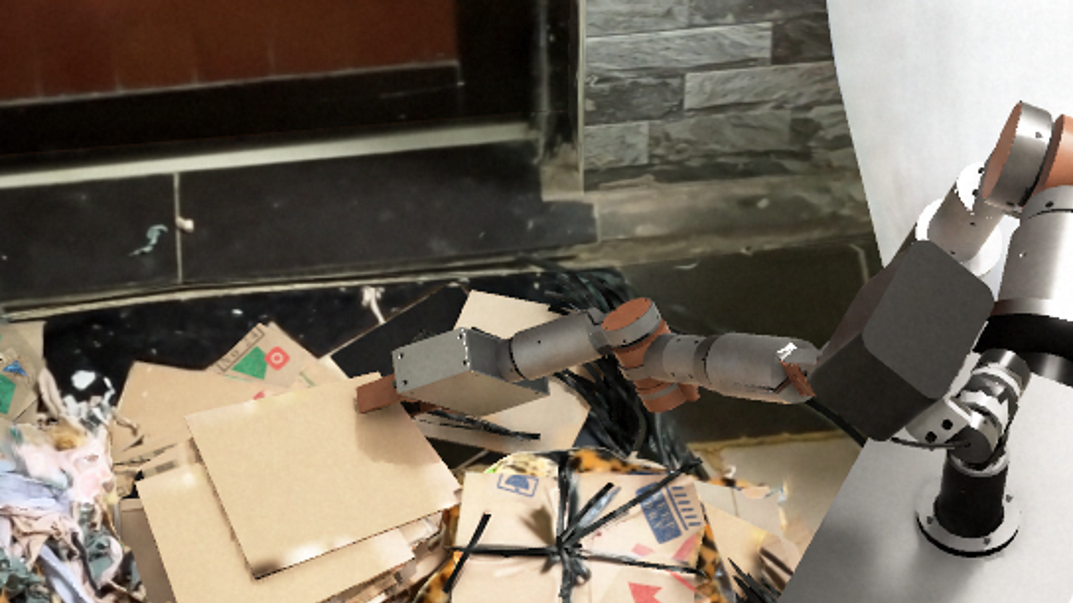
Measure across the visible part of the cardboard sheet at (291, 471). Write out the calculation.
Physical size ≈ 20.9 cm
Opposite edges: (219, 498), (417, 425)
Size in pixels = √((417 - 219)² + (498 - 425)²) = 211 px
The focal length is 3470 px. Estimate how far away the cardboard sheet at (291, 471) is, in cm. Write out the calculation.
Distance = focal length × physical size / size in pixels = 3470 × 20.9 / 211 = 343.7 cm
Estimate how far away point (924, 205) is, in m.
3.220
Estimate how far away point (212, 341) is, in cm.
354.4
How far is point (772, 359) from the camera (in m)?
3.076
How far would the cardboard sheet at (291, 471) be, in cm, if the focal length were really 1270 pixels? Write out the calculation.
Distance = focal length × physical size / size in pixels = 1270 × 20.9 / 211 = 125.8 cm
